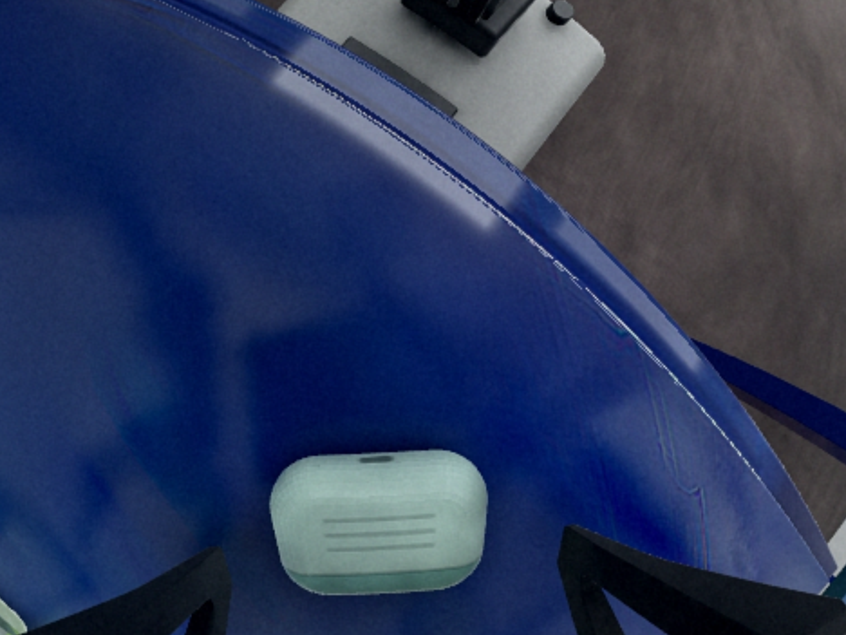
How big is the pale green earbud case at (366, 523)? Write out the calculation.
Physical size ≈ 5.7 cm
Edges: (274, 528), (486, 517)
Size in the image = √((486 - 274)² + (528 - 517)²) = 212 px
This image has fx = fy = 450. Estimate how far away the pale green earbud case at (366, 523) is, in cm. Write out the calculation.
Distance = focal length · physical size / size in the image = 450 · 5.7 / 212 = 12.1 cm
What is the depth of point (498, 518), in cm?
13.7
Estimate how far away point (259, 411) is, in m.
0.122
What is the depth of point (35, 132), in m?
0.093
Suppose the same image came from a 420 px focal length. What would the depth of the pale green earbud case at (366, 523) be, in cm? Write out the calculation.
Distance = focal length · physical size / size in the image = 420 · 5.7 / 212 = 11.3 cm
